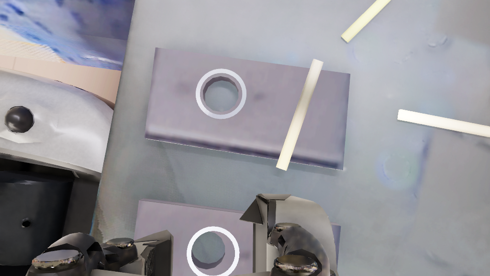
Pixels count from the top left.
The thin washer at (210, 113) is approximately 1.0 inches in width.
The thin washer at (210, 113) lies at roughly 6.4 inches from the camera.
From the viewpoint of this photo, the pale yellow stick at (373, 10) is 6.9 inches away.
The distance from the camera to the purple-grey rectangular block at (169, 108) is 6.5 inches.
